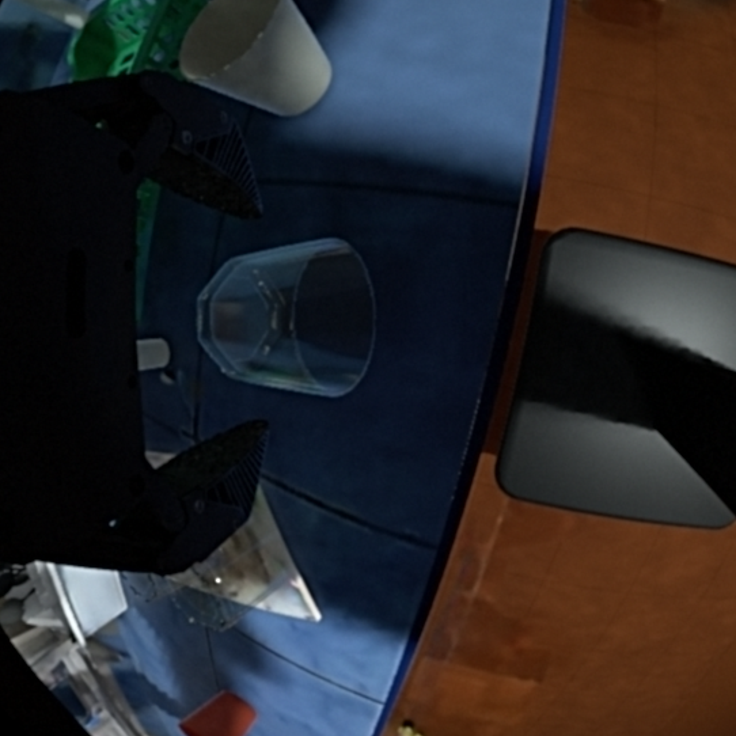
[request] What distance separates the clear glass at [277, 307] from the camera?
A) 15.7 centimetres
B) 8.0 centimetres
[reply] A
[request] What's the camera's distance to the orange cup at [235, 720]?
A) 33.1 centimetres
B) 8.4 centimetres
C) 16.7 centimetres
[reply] A
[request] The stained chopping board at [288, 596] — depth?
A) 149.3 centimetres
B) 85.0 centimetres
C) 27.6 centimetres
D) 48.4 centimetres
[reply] C
